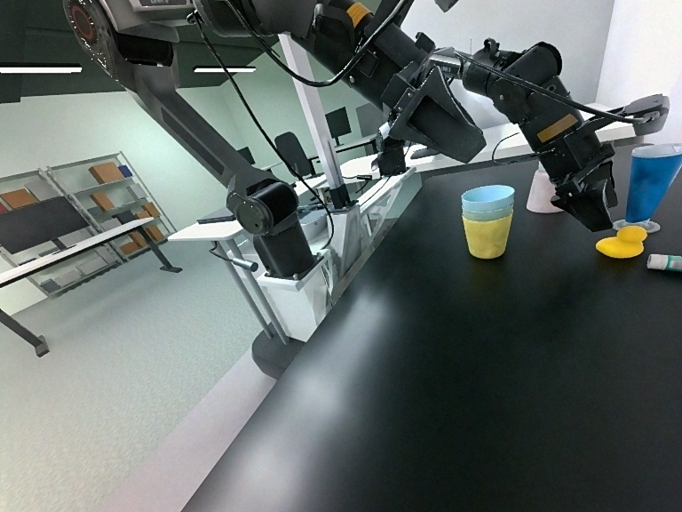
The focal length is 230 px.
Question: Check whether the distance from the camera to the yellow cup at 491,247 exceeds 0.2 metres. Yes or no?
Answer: yes

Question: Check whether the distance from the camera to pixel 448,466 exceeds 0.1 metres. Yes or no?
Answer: yes

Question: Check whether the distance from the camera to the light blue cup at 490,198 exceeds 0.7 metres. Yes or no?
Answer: no

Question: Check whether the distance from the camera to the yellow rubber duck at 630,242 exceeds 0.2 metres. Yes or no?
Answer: yes

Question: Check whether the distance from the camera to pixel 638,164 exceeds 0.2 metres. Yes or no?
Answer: yes

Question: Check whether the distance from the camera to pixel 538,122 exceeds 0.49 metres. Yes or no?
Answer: no

